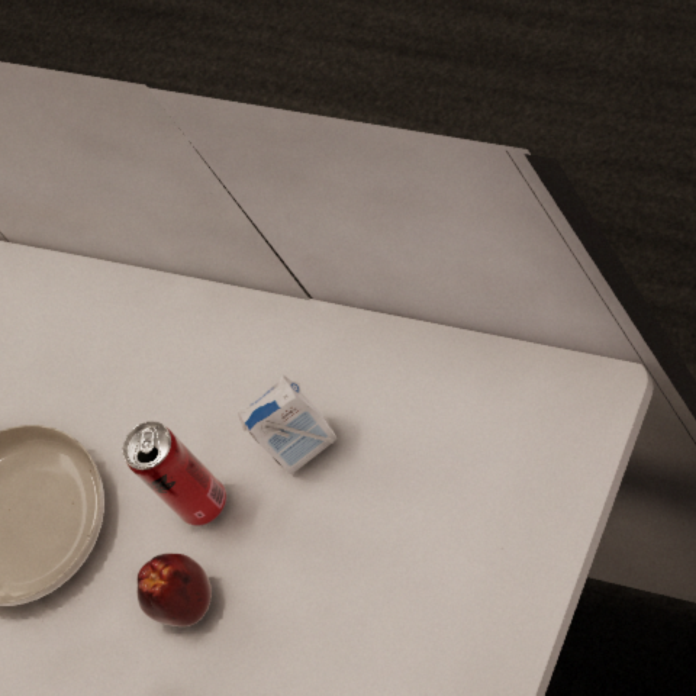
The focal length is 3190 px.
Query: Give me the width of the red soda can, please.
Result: 0.2ft
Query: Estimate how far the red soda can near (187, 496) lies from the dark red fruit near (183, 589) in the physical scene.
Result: 0.3ft
